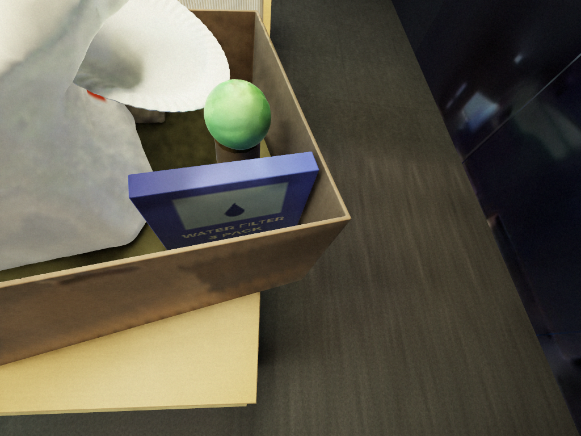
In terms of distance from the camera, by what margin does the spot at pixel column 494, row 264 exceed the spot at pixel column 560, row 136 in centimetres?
23.4 centimeters
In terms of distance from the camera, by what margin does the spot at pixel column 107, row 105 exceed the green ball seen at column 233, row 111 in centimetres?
6.4 centimeters
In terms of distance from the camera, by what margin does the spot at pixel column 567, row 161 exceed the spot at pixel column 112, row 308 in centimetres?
87.5 centimeters
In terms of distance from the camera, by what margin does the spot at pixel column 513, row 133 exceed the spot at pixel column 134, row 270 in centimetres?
120.1 centimeters
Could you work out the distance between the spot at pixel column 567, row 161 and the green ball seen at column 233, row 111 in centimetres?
158.3 centimeters
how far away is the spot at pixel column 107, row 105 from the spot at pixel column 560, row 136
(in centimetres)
172.0 centimeters
